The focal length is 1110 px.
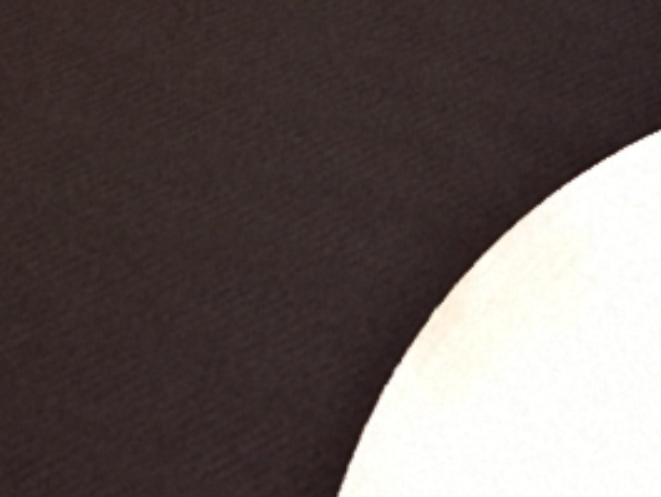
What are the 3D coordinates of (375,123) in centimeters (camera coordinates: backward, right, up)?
(-13.4, 0.6, 1.5)

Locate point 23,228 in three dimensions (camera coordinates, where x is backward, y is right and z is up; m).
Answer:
(-0.131, -0.034, 0.002)

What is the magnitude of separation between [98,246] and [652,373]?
6.3cm

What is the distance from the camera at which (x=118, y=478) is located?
113 millimetres

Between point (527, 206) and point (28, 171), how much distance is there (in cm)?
5.8

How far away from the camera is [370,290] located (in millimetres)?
121

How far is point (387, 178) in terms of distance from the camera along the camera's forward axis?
0.13 metres

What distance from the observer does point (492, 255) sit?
113mm

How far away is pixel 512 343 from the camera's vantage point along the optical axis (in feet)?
0.35

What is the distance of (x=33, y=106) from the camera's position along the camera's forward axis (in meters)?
0.14

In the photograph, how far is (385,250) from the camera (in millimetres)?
124

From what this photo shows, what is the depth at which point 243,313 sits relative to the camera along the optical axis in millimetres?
122

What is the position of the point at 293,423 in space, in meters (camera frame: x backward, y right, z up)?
(-0.114, -0.004, -0.018)

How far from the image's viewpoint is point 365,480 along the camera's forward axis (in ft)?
0.33
